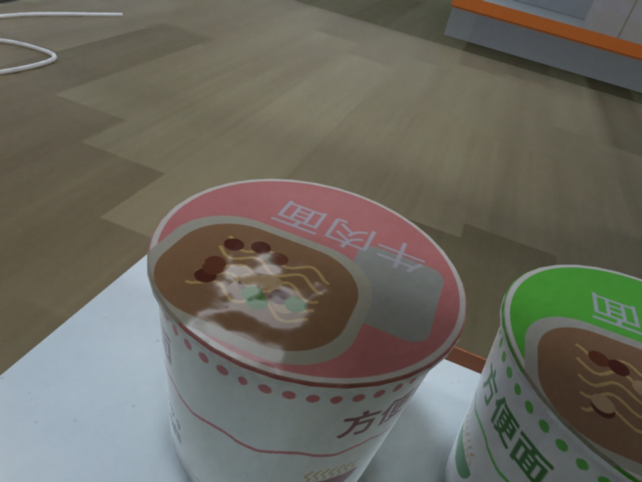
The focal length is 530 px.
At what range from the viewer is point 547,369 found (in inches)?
7.53

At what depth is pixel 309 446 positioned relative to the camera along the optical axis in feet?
0.636

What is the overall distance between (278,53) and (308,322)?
3.616 feet

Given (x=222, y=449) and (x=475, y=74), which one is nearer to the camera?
(x=222, y=449)

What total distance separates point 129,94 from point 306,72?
403 millimetres

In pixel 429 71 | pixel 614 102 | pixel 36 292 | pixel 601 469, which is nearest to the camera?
pixel 601 469

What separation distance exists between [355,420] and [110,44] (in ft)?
3.360

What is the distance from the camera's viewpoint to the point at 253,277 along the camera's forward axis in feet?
0.654

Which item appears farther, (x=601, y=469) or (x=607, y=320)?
(x=607, y=320)

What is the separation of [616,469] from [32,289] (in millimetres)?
462

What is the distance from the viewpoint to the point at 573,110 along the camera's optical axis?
4.258ft

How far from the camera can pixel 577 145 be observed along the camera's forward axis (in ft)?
3.561

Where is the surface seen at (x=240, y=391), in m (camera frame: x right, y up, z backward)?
(-0.027, -0.050, -0.177)

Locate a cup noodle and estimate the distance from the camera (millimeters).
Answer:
(278, 304), 190 millimeters

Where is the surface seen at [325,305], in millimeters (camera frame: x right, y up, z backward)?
(1, -24, -195)

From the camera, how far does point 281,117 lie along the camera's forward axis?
0.896 metres

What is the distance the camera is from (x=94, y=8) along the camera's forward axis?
118.0 centimetres

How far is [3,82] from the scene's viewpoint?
790mm
